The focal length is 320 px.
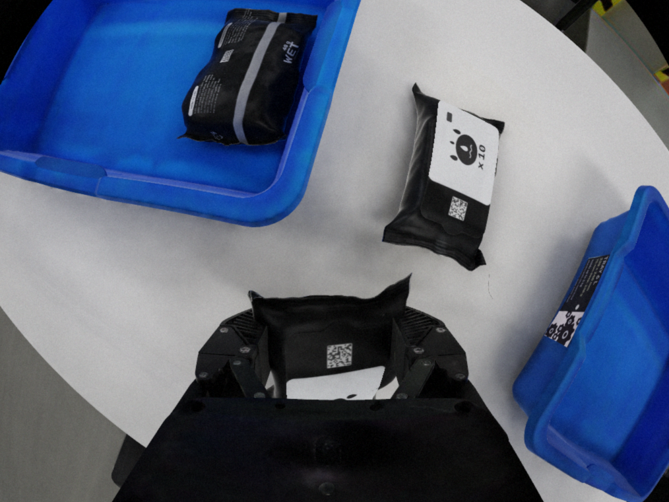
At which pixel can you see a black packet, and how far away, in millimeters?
(447,178), 196 millimeters

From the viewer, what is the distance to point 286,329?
0.487 ft

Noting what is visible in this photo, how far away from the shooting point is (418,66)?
240 mm

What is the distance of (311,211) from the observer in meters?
0.231

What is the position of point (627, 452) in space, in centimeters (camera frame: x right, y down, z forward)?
(38.0, 26.2, 23.3)

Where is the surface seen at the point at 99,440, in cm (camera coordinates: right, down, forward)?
(-96.2, 77.4, 90.5)

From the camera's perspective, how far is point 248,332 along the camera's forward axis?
0.143 m

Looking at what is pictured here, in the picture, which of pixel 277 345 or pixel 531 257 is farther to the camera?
pixel 531 257

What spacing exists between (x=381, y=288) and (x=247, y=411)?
0.567 feet

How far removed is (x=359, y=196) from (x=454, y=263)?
3.52 inches

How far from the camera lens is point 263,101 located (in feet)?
0.632

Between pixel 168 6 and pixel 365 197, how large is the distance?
27.7cm

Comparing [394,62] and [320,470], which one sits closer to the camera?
[320,470]

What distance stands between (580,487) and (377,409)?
43.4cm

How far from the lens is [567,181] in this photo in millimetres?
247

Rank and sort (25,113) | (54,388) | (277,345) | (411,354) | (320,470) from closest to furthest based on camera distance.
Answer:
1. (320,470)
2. (411,354)
3. (277,345)
4. (25,113)
5. (54,388)

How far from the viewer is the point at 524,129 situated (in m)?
0.245

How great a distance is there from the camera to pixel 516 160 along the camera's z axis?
243mm
